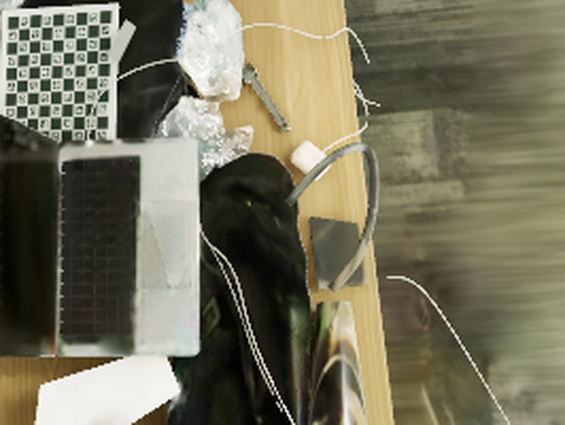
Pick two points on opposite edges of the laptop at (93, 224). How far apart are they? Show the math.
Physical span ≈ 34.3 cm
Opposite edges: (93, 140), (93, 357)
Span in pixels = 357 − 140 = 217 px
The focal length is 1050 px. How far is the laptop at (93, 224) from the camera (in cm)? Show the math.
Depth = focal length × physical span / span in pixels = 1050 × 34.3 / 217 = 166.0 cm
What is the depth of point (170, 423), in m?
1.646
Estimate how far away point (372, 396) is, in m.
1.708
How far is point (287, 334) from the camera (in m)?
1.664
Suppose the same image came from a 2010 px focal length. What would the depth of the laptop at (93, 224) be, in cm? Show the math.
Depth = focal length × physical span / span in pixels = 2010 × 34.3 / 217 = 317.7 cm
